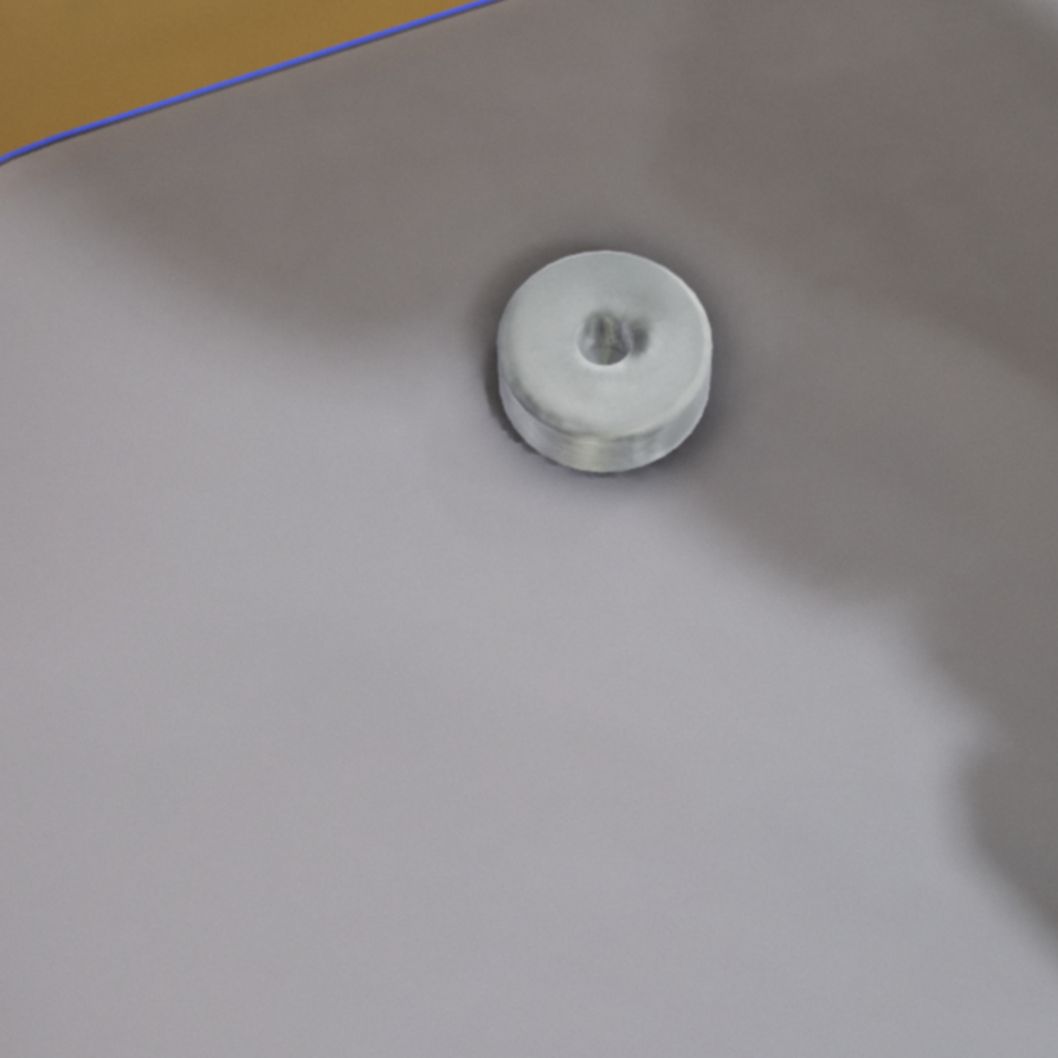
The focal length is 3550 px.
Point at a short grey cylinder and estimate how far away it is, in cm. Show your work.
Location: (625, 353)
Edge pixels: (604, 250), (604, 471)
Span in the image = 471 - 250 = 221 px
Actual span: about 2.6 cm
Distance from the camera = focal length * actual span / span in the image = 3550 * 2.6 / 221 = 41.8 cm
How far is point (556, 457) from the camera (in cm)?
40.6
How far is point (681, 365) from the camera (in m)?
0.403
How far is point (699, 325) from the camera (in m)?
0.405
